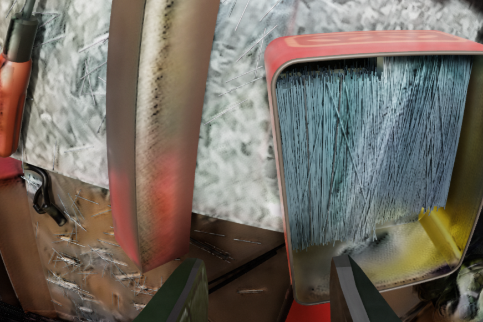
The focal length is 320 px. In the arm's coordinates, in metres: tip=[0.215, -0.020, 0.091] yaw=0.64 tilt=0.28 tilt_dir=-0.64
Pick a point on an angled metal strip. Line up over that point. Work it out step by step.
Angled metal strip: at (151, 118)
Where the gripper would land: (260, 141)
Gap right in the picture ≈ -0.046 m
Gap up in the picture ≈ 0.025 m
Picture right, in the arm's axes = (cos(yaw), sin(yaw)) = (cos(0.64), sin(0.64)) = (0.802, 0.597)
Picture up, in the arm's axes = (-sin(yaw), cos(yaw)) = (-0.597, 0.802)
Move = gap right * picture right + gap up * picture up = -0.046 * (0.802, 0.597) + 0.025 * (-0.597, 0.802) = (-0.052, -0.007) m
Target = tip + move = (0.215, -0.020) + (-0.052, -0.007) = (0.163, -0.027) m
Distance to move = sqrt((-0.052)^2 + (-0.007)^2) = 0.052 m
Lined up already (within 0.02 m)? 0.052 >= 0.02, so no
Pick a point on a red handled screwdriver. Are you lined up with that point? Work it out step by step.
Red handled screwdriver: at (6, 136)
Where the gripper would land: (260, 141)
Gap right in the picture ≈ -0.139 m
Gap up in the picture ≈ 0.019 m
Picture right, in the arm's axes = (cos(yaw), sin(yaw)) = (cos(0.64), sin(0.64)) = (0.802, 0.597)
Picture up, in the arm's axes = (-sin(yaw), cos(yaw)) = (-0.597, 0.802)
Move = gap right * picture right + gap up * picture up = -0.139 * (0.802, 0.597) + 0.019 * (-0.597, 0.802) = (-0.123, -0.068) m
Target = tip + move = (0.215, -0.020) + (-0.123, -0.068) = (0.092, -0.088) m
Distance to move = sqrt((-0.123)^2 + (-0.068)^2) = 0.141 m
Lined up (within 0.02 m)? 0.141 >= 0.02, so no
